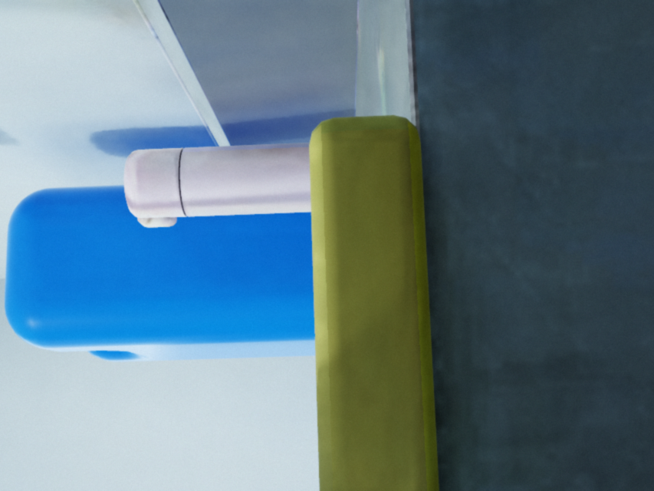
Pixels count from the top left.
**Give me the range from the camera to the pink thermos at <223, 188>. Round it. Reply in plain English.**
72 centimeters from the camera.

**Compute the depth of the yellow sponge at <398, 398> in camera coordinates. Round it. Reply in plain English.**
Approximately 15 centimeters.

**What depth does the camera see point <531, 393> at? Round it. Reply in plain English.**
Depth: 18 centimeters.

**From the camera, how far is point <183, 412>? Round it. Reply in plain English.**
Its depth is about 201 centimeters.

